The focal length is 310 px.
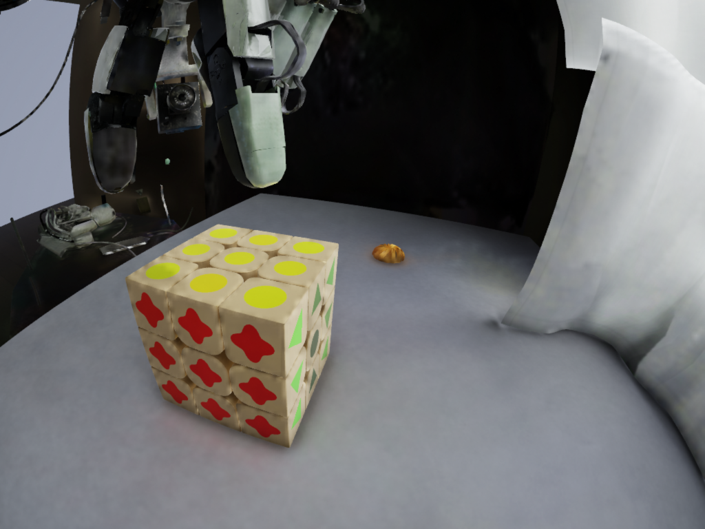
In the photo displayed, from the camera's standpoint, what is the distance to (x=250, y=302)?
122 millimetres

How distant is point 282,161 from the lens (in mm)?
93

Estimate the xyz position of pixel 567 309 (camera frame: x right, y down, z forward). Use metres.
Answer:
(0.201, 0.042, 0.243)

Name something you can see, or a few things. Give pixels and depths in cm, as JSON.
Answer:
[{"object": "puzzle cube", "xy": [254, 293], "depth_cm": 12.9}, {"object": "white curtain", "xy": [632, 261], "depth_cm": 19.6}]

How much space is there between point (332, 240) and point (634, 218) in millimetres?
367

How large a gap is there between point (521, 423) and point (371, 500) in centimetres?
11.6

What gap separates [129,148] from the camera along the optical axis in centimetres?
13.9

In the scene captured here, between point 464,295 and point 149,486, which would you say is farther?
point 464,295

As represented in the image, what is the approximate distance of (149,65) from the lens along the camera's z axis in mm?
129

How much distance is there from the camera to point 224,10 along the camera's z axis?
6.9cm

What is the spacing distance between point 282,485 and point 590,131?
0.272 m

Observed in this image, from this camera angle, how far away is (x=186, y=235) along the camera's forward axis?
1.335ft

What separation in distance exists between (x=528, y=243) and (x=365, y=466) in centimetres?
55.2

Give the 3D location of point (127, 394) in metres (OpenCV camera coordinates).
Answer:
(-0.148, 0.085, 0.157)

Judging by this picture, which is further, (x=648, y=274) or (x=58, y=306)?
(x=58, y=306)

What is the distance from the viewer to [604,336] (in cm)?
26.3

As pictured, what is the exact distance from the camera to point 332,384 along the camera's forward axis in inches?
7.87

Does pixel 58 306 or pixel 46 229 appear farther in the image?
pixel 46 229
